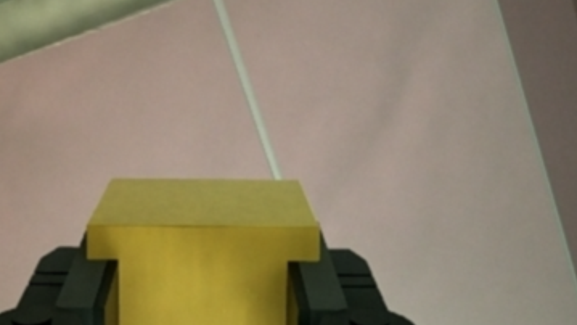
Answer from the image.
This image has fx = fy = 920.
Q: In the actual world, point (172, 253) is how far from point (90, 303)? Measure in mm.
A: about 18 mm
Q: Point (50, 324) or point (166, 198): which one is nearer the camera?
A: point (50, 324)
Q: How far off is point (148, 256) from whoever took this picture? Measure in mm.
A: about 133 mm
